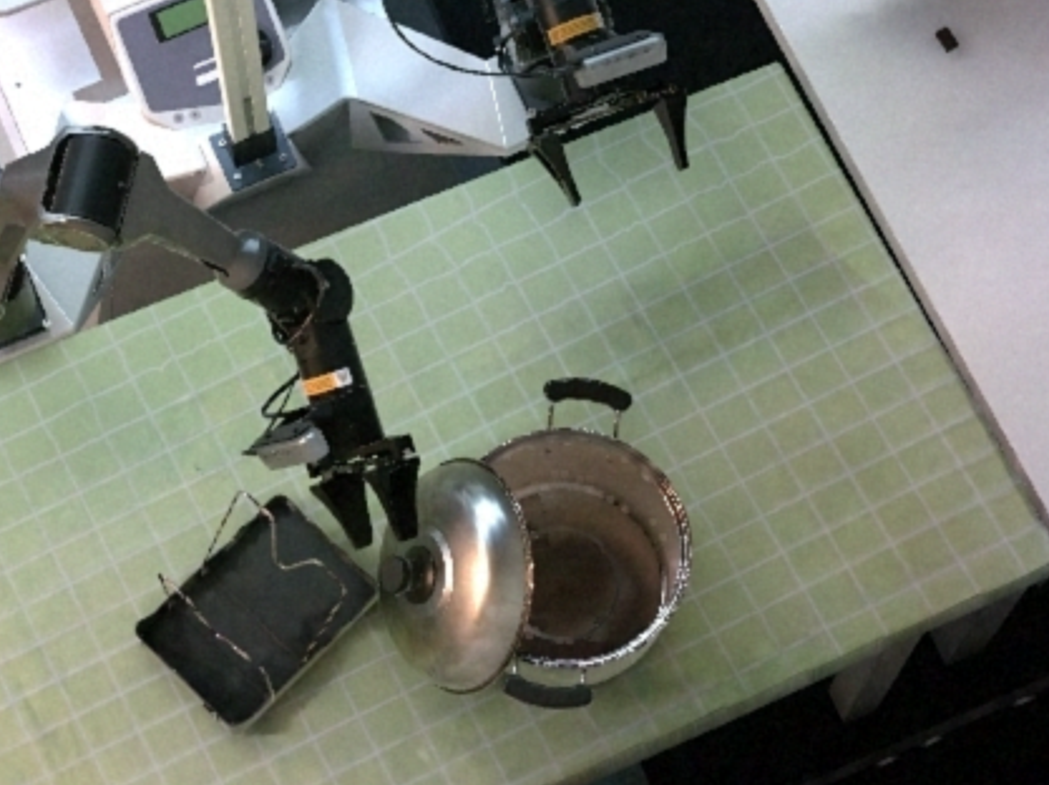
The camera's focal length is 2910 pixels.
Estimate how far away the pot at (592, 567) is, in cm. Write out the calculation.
Real size ≈ 28.0 cm
Opposite edges: (575, 377), (602, 681)
Apparent size = √((602 - 575)² + (681 - 377)²) = 305 px
Distance from the camera = focal length × real size / apparent size = 2910 × 28.0 / 305 = 267.1 cm
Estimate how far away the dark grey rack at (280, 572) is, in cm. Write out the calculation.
Real size ≈ 19.6 cm
Opposite edges: (178, 678), (321, 530)
Apparent size = √((321 - 178)² + (678 - 530)²) = 206 px
Distance from the camera = focal length × real size / apparent size = 2910 × 19.6 / 206 = 276.9 cm
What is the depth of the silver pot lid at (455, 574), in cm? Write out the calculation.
Real size ≈ 21.4 cm
Opposite edges: (455, 458), (455, 694)
Apparent size = 694 - 458 = 236 px
Distance from the camera = focal length × real size / apparent size = 2910 × 21.4 / 236 = 263.9 cm
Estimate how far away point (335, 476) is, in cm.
264.9
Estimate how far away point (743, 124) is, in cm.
289.9
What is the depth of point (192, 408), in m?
2.83
